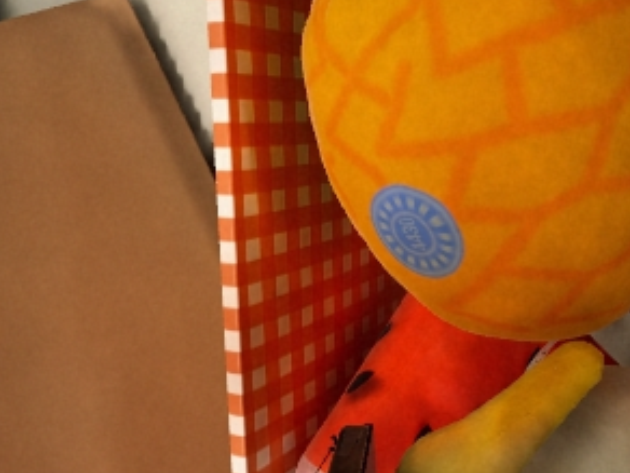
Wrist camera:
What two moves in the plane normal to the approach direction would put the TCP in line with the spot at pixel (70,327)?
15.1 cm left; 0.1 cm up
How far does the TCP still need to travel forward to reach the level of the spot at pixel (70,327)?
7.5 cm
